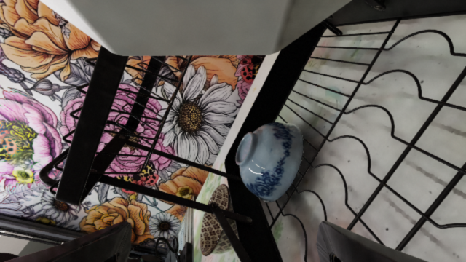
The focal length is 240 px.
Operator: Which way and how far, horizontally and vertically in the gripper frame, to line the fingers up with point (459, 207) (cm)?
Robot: Right: 15.5 centimeters; down: 1.6 centimeters.
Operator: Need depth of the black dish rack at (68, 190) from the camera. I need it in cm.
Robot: 18.5 centimeters.
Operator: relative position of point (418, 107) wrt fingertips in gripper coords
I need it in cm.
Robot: Right: 16.8 centimeters; up: 4.4 centimeters; forward: 11.8 centimeters.
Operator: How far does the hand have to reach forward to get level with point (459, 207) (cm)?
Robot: 5.3 centimeters.
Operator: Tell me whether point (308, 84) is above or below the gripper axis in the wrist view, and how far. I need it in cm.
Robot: Up: 6.0 centimeters.
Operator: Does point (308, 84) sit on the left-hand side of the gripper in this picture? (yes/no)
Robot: No.
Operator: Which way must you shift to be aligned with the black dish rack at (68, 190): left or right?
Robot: Left.
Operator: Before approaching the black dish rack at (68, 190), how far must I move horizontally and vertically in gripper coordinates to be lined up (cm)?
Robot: Left: 12.5 centimeters; down: 1.7 centimeters.
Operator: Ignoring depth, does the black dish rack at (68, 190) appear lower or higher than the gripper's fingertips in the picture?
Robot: Higher.
